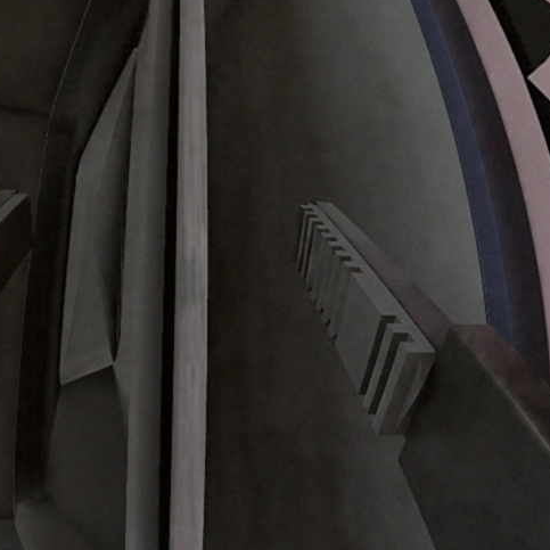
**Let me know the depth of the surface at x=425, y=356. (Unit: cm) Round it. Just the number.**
5

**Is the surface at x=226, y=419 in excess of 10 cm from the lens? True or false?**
true

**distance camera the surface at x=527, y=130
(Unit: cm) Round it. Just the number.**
11

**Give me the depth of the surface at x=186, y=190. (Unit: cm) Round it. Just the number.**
10

